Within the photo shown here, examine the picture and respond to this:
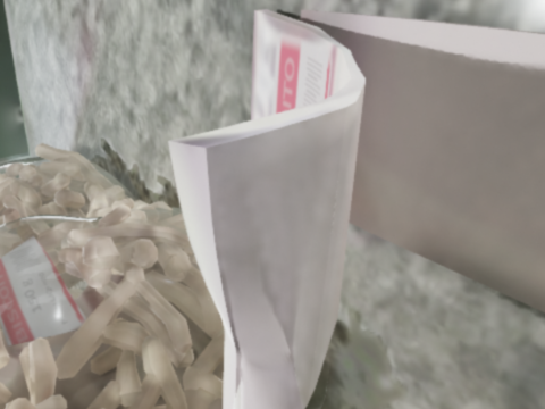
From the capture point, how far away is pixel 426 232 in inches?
8.77

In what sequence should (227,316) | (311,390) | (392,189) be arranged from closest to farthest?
(227,316) < (311,390) < (392,189)

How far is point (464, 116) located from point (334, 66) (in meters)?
0.06

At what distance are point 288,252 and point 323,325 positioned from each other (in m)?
0.06

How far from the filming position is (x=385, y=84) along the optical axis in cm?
21.6

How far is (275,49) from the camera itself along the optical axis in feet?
0.79

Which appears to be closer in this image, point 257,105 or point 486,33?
point 486,33

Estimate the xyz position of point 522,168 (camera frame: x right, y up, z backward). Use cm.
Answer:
(9.3, 1.3, -18.6)

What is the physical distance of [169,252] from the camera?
0.27 metres

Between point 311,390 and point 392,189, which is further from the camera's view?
point 392,189

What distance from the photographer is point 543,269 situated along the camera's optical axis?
19.2cm

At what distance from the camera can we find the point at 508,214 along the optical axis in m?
0.20

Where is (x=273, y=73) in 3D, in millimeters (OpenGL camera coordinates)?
(0, 68, -248)

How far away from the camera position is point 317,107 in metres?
0.10

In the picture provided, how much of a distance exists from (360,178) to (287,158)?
0.16 metres

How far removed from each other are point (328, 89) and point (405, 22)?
4.2cm

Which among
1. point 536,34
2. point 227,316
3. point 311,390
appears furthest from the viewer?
point 536,34

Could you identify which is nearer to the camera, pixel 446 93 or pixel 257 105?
pixel 446 93

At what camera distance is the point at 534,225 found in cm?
18.9

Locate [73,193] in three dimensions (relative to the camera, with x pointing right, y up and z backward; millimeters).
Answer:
(-164, 9, -378)

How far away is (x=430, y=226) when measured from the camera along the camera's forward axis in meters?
0.22

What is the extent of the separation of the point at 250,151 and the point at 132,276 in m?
0.19
